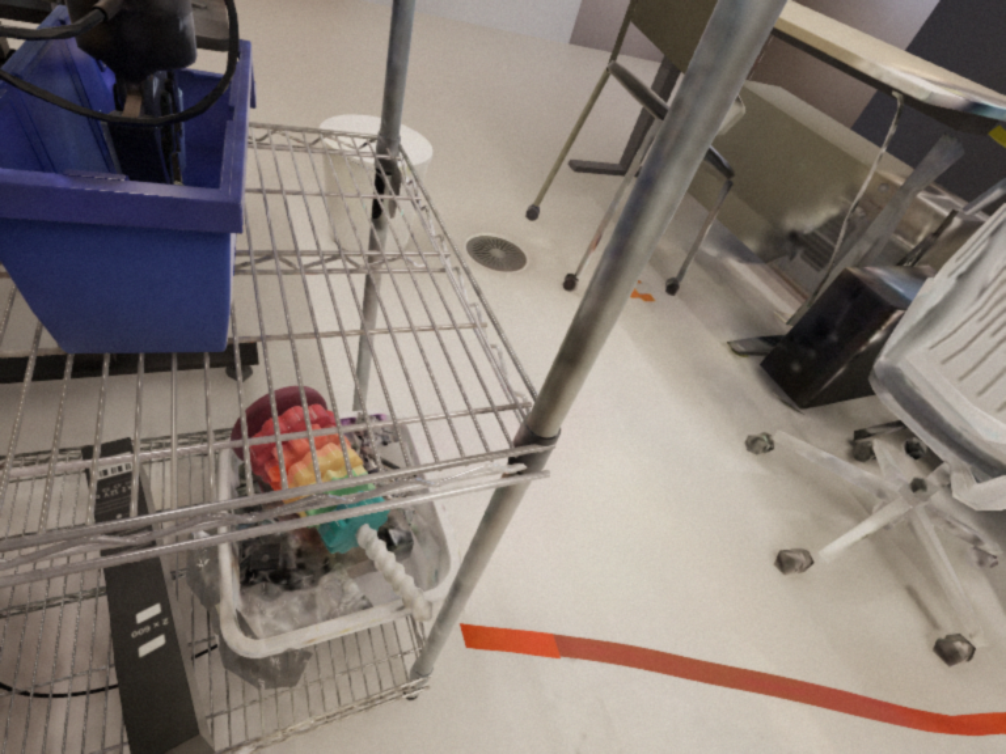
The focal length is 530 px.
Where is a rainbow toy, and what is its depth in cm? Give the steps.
Location: (400, 580)
Opposite edges: (359, 528), (430, 620)
Size in the image = √((430 − 359)² + (620 − 528)²) = 116 px
True size ≈ 15.7 cm
Depth = focal length × true size / size in the image = 530 × 15.7 / 116 = 71.7 cm
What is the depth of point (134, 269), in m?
0.32
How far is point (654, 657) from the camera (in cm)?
105.6
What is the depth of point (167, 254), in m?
0.32
